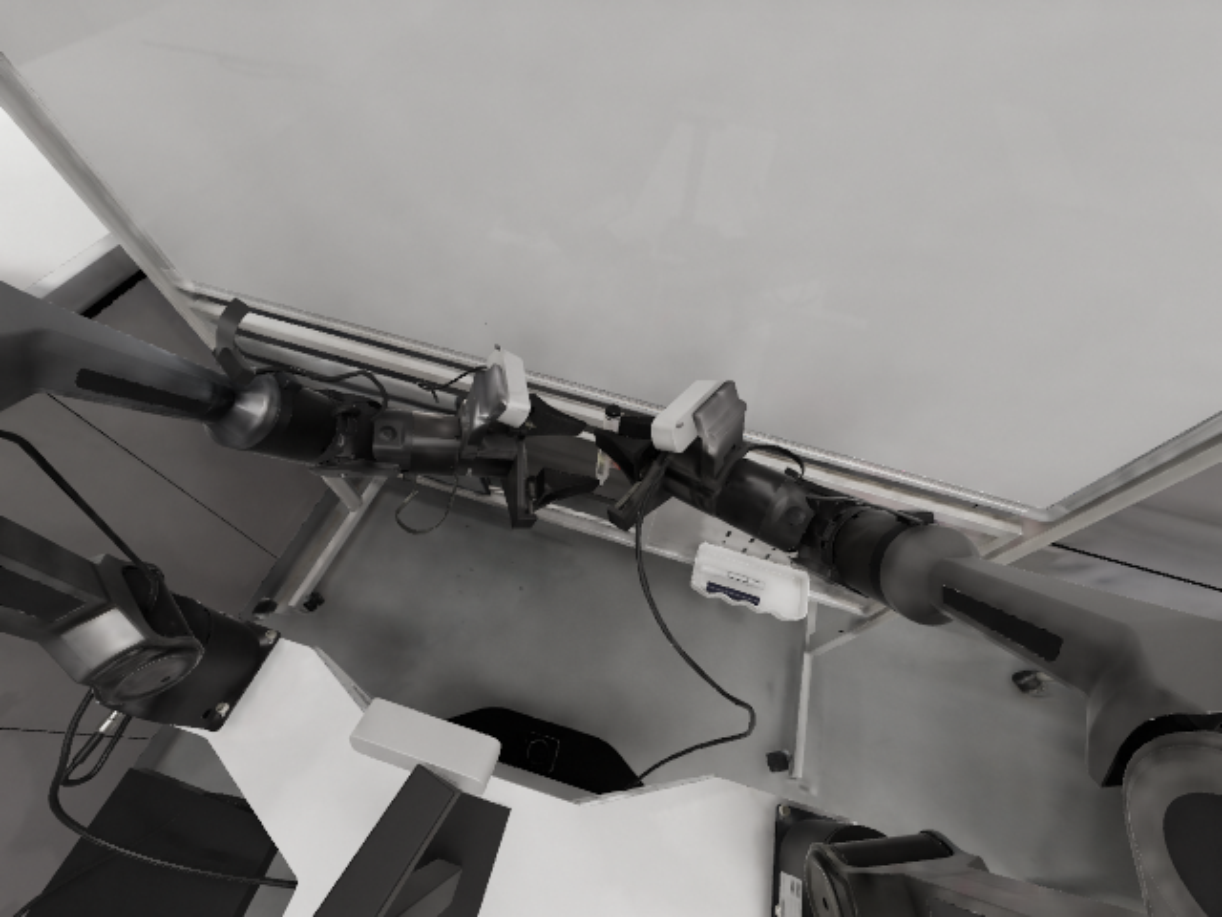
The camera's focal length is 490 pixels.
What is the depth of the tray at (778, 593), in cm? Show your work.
True size ≈ 19.9 cm
Edges: (695, 563), (807, 597)
Size in the image = √((807 - 695)² + (597 - 563)²) = 117 px
Depth = focal length × true size / size in the image = 490 × 19.9 / 117 = 83.3 cm
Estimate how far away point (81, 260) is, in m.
0.67
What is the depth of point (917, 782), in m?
1.10
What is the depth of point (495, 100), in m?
0.37
